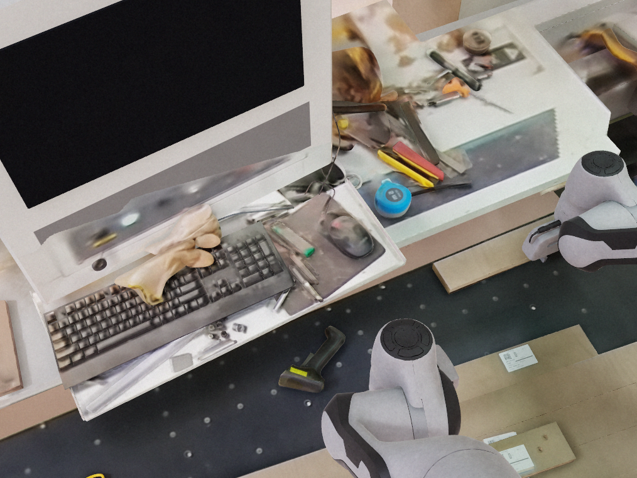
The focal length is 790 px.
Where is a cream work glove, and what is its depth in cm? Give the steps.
Location: (175, 252)
Edges: (137, 293), (218, 221)
Size in the image = sqrt((218 - 137)^2 + (293 - 221)^2) = 108 px
Real size: about 19.8 cm
Depth = focal length * real size / size in the image = 790 * 19.8 / 108 = 144.8 cm
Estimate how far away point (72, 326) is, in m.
1.405
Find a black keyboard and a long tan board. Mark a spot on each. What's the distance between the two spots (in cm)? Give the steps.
Black keyboard: pixel (247, 278), depth: about 140.9 cm
Long tan board: pixel (539, 402), depth: about 146.2 cm
Offset in the image plane: about 59.0 cm
Depth offset = 146.2 - 140.9 = 5.3 cm
Total distance = sqrt(offset in the image plane^2 + depth offset^2) = sqrt(59.0^2 + 5.3^2) = 59.2 cm
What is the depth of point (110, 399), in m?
1.342
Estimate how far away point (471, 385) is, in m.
1.494
